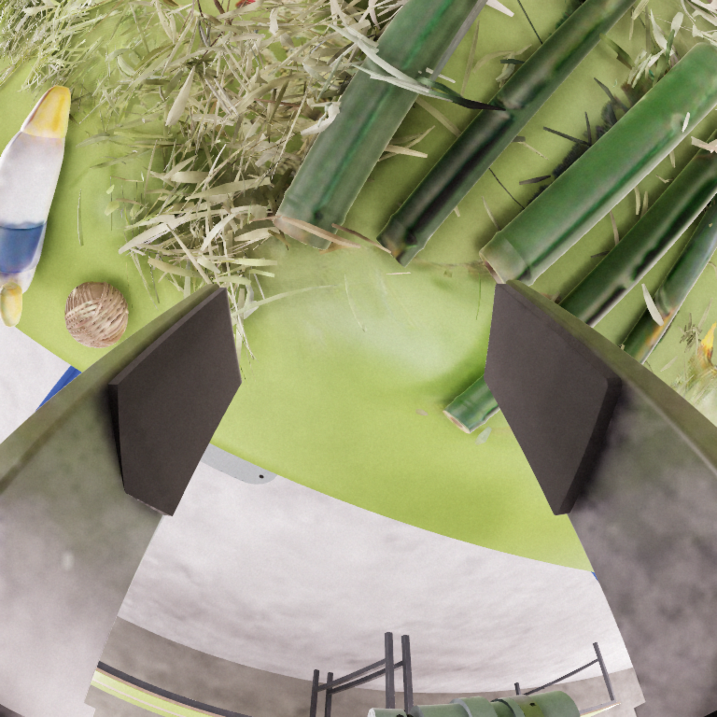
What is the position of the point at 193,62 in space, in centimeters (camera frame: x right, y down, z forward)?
(-9.0, -16.3, 14.3)

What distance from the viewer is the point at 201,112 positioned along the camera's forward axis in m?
0.164

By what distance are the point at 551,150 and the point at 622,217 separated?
0.215 feet

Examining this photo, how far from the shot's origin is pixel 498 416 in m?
0.245

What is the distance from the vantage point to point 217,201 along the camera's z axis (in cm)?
17.7

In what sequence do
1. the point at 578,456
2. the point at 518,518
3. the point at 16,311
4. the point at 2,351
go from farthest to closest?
the point at 2,351 > the point at 518,518 > the point at 16,311 > the point at 578,456

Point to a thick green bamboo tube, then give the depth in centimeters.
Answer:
[657, 119], 12.5 centimeters

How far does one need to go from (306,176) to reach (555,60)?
0.148 metres

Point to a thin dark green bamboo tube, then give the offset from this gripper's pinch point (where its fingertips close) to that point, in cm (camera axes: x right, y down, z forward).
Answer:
(456,183), offset (4.6, -7.9, 6.6)

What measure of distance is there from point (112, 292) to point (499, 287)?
219mm

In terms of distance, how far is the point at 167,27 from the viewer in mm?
133

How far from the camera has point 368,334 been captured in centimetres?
22.1

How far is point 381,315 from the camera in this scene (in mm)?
216

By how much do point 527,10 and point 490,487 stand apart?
0.339 m

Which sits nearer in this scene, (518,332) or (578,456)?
(578,456)

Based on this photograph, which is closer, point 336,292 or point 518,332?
point 518,332

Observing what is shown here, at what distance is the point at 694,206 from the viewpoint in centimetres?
14.9

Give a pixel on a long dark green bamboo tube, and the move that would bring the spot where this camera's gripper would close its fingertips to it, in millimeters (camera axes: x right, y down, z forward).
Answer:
(647,233), offset (172, -68, 70)

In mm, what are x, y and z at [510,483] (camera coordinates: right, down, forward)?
(124, 102, 274)

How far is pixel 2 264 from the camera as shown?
158mm
